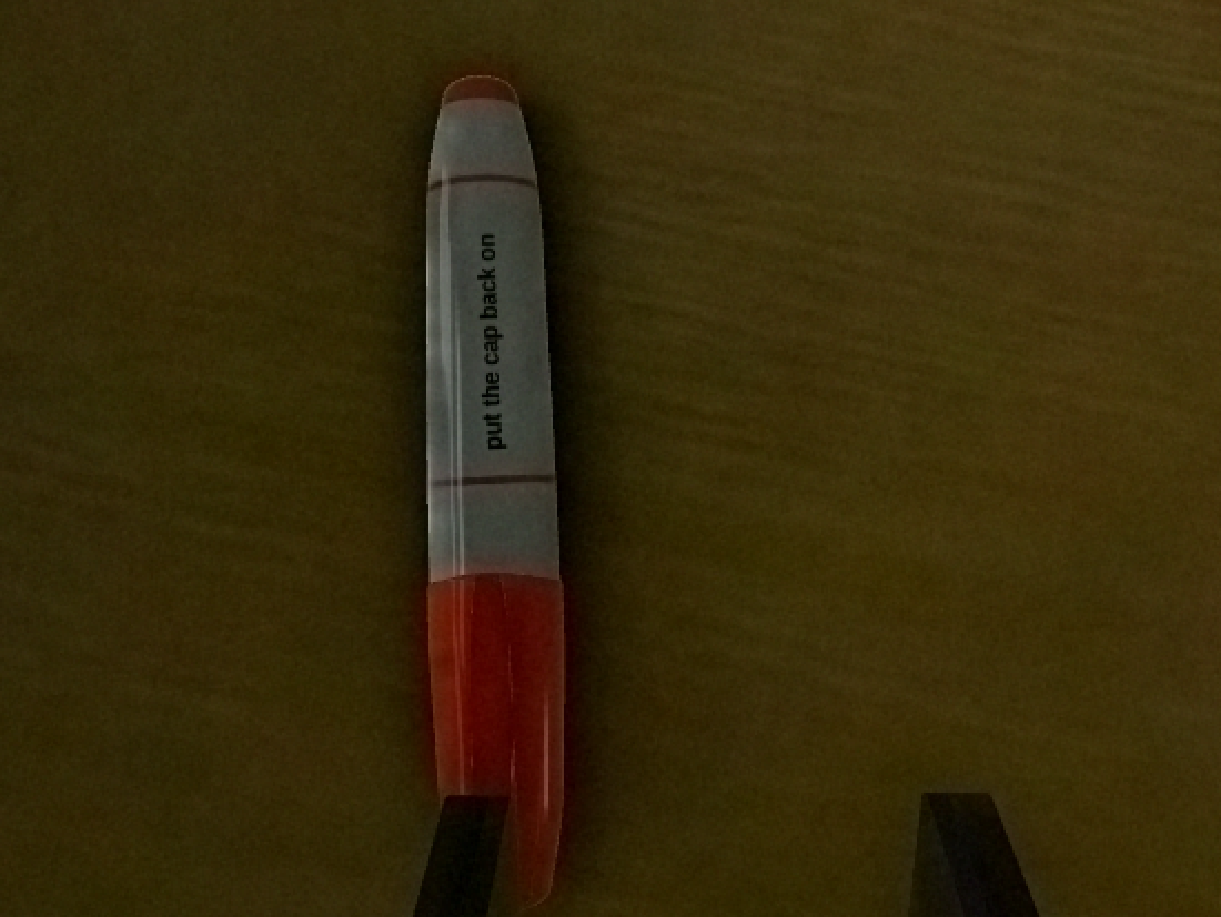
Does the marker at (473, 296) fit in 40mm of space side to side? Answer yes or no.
Yes
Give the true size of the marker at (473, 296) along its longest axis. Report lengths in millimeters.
About 85mm
